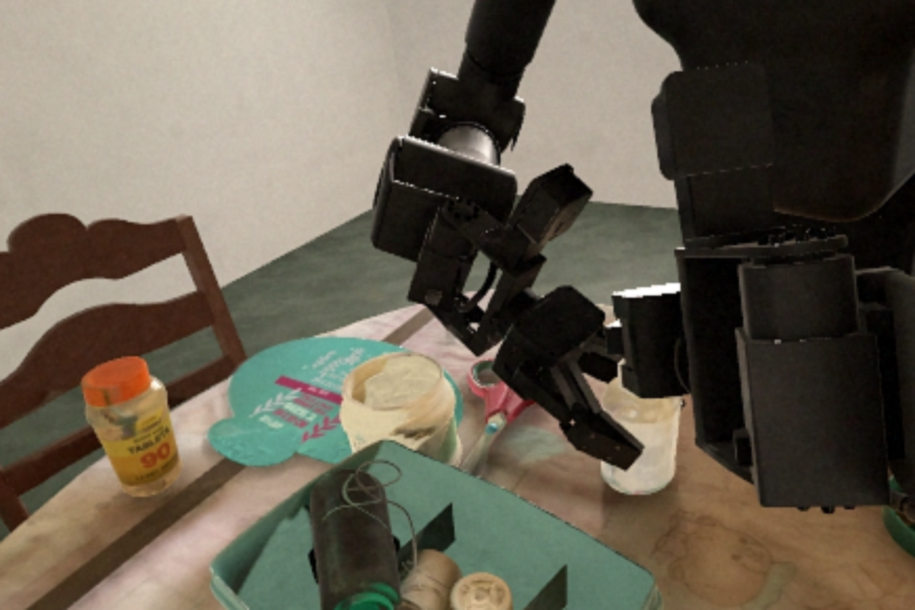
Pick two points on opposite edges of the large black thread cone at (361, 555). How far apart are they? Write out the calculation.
Actual span ≈ 4.5 cm
Opposite edges: (316, 561), (395, 552)
Span in the image = √((395 − 316)² + (561 − 552)²) = 80 px
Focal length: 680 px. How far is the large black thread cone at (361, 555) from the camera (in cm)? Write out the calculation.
Distance from the camera = focal length × actual span ÷ span in the image = 680 × 4.5 ÷ 80 = 38.2 cm
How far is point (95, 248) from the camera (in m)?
0.907
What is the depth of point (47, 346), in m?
0.880
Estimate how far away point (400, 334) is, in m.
0.768
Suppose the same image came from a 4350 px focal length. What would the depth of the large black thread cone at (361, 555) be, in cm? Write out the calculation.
Distance from the camera = focal length × actual span ÷ span in the image = 4350 × 4.5 ÷ 80 = 244.7 cm
